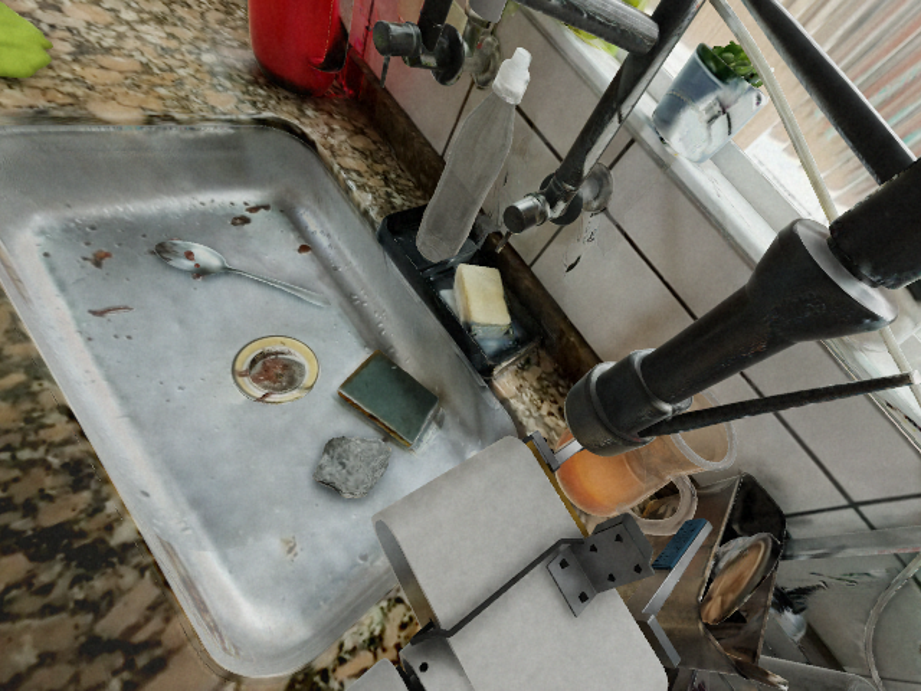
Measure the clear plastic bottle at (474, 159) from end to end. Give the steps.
Actual size ≈ 20.0 cm
Edges: (426, 258), (504, 100)
Apparent size = √((504 − 426)² + (258 − 100)²) = 176 px
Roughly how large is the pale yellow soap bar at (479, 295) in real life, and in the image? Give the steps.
Actual size ≈ 9.3 cm
Edges: (473, 265), (489, 336)
Apparent size = √((489 − 473)² + (336 − 265)²) = 73 px
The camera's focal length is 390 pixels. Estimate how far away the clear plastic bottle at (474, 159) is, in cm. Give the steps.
Depth = focal length × actual size ÷ apparent size = 390 × 20.0 ÷ 176 = 44.3 cm
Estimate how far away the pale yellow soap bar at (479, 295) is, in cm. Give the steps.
Depth = focal length × actual size ÷ apparent size = 390 × 9.3 ÷ 73 = 49.7 cm
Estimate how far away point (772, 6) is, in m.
0.17
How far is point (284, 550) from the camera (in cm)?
39.1
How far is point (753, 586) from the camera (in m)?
0.24
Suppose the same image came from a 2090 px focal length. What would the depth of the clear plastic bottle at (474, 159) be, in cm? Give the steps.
Depth = focal length × actual size ÷ apparent size = 2090 × 20.0 ÷ 176 = 237.5 cm
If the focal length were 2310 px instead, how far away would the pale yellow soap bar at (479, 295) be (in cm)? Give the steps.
Depth = focal length × actual size ÷ apparent size = 2310 × 9.3 ÷ 73 = 294.3 cm
